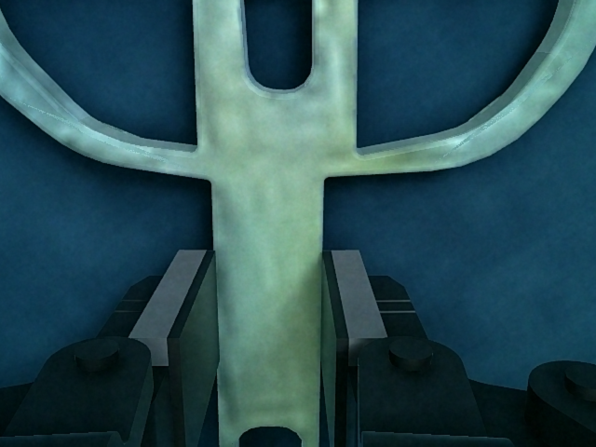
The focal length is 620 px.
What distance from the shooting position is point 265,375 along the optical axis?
11.8 cm

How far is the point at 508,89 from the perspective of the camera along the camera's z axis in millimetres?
108

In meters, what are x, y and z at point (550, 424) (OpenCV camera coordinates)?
(0.026, 0.021, 0.063)

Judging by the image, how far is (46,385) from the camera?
2.62 inches

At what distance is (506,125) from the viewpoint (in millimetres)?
104

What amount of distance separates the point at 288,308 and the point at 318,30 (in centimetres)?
4.9

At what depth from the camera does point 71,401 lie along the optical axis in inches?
2.50

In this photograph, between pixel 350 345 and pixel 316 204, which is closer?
pixel 350 345

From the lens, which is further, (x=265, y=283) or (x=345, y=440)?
(x=265, y=283)

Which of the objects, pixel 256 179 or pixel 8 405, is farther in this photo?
pixel 256 179

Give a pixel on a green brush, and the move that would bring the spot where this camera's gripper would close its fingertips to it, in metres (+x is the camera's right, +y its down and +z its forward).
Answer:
(273, 368), offset (0.000, 0.011, 0.007)

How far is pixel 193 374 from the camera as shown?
89 mm

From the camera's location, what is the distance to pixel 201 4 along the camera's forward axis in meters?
0.098

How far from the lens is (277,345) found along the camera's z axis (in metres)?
0.116

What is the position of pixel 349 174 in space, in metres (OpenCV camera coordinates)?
(0.009, -0.008, 0.107)

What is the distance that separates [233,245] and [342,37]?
1.58 inches

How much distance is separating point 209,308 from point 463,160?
0.050 m
